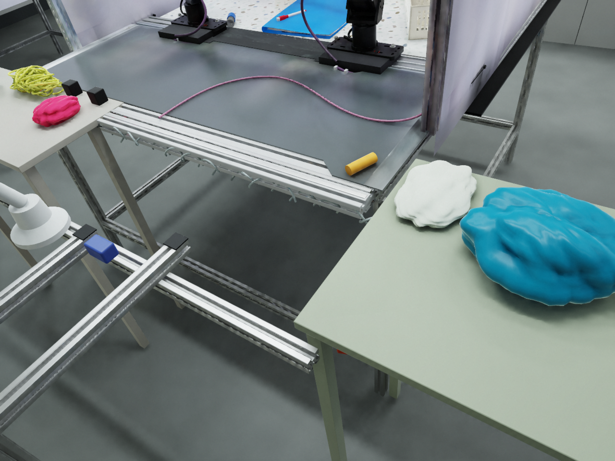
From where the picture was taken, the pink cable near <271, 77> is about 116.8 centimeters away.
From the lens, the orange cylinder near <363, 163> is about 83.8 centimeters away.
From the lens, the spot at pixel <326, 358> is about 68.7 centimeters away.
Looking through the camera, the spot at pixel <233, 106> is about 108.4 centimeters away.
